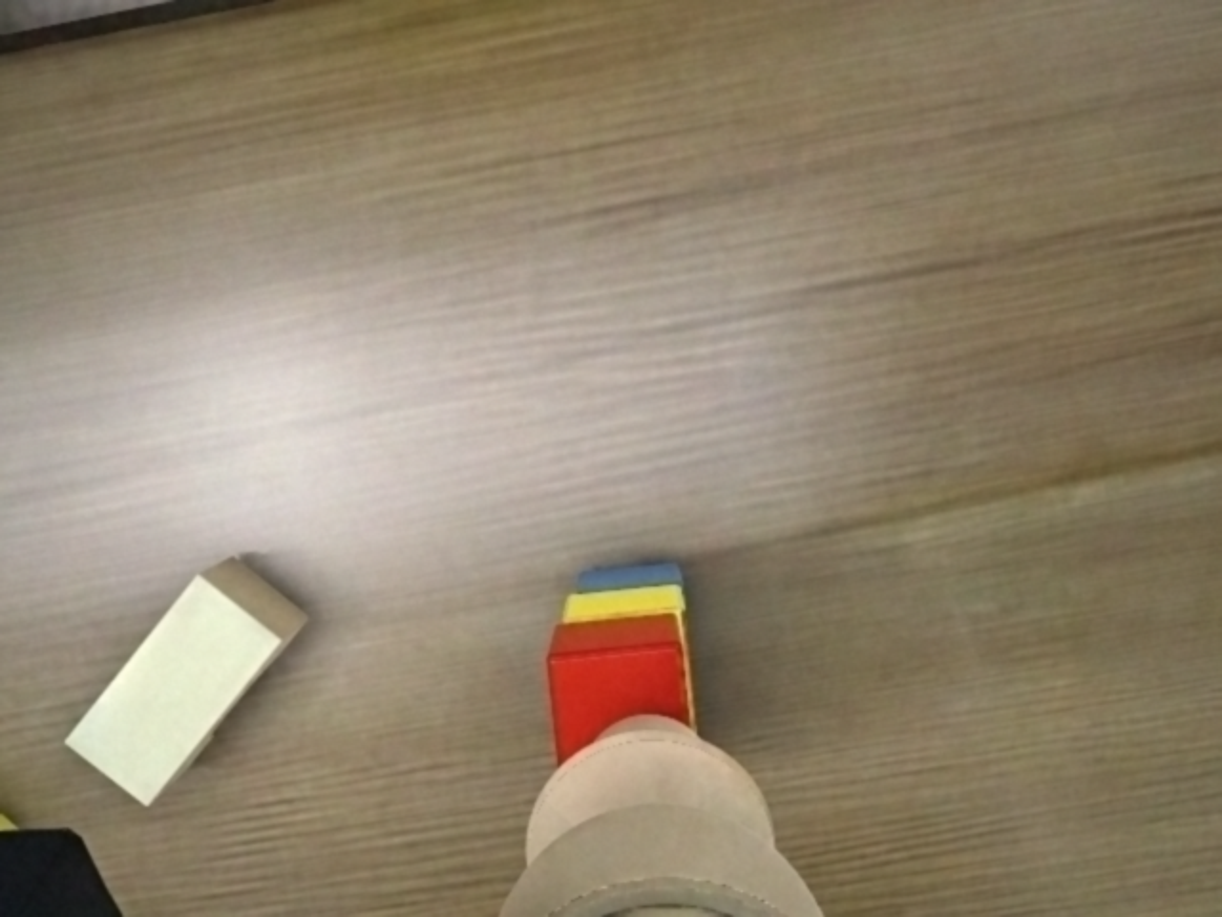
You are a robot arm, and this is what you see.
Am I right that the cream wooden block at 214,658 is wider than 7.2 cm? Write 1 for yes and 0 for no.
0

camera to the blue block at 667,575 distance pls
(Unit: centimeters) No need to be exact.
About 32 cm

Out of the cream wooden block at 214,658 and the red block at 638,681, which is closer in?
The red block

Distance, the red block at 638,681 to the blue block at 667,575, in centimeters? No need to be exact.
About 7 cm

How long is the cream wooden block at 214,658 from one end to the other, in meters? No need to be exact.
About 0.07 m

